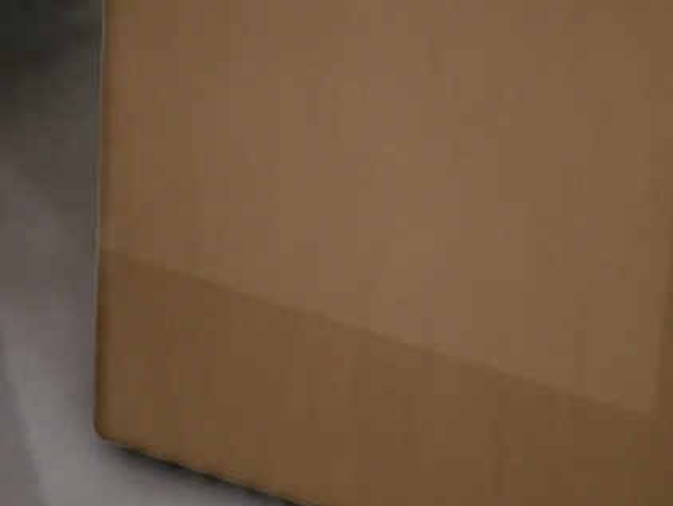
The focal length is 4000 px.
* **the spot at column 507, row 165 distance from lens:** 58cm
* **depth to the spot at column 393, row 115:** 58cm
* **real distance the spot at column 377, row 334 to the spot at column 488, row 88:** 6cm
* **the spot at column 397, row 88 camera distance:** 58cm
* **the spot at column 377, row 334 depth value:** 61cm
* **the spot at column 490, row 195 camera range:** 58cm
